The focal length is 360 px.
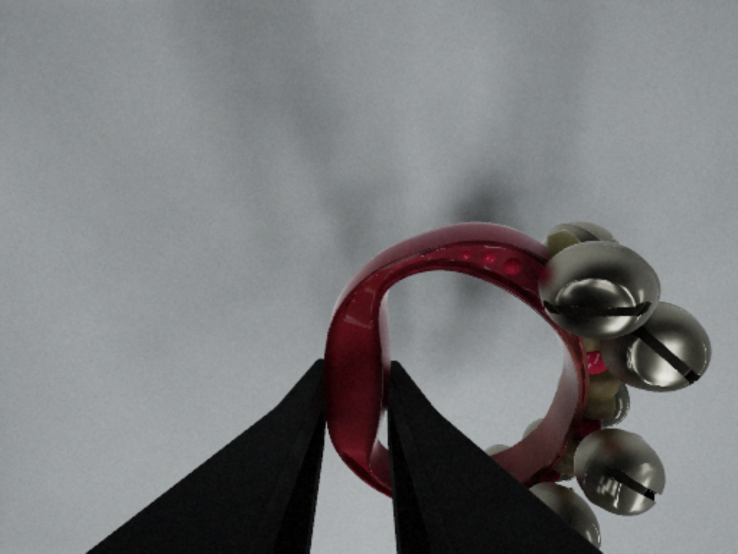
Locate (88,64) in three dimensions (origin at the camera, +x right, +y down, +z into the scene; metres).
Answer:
(-0.092, -0.070, 0.118)

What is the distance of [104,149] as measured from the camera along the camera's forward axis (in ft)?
0.428

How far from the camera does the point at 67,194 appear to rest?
138 mm

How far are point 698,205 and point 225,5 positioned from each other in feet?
0.607

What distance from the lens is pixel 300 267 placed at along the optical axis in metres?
0.153

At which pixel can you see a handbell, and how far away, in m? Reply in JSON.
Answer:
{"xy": [584, 276], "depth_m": 0.063}

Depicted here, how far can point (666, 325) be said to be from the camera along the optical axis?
7.2 centimetres

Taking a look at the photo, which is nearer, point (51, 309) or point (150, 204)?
point (150, 204)

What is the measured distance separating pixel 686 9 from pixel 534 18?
0.048 meters

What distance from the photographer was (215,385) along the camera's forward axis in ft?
0.598

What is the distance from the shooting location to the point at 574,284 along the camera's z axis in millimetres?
64

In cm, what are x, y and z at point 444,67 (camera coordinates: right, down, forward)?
(2.5, -6.9, 12.0)

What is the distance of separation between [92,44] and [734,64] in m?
0.210

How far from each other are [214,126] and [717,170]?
7.33 inches

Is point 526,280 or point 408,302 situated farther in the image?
point 408,302

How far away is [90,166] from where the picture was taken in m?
0.133

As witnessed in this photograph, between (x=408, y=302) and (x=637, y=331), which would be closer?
(x=637, y=331)

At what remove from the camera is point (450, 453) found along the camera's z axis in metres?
0.064
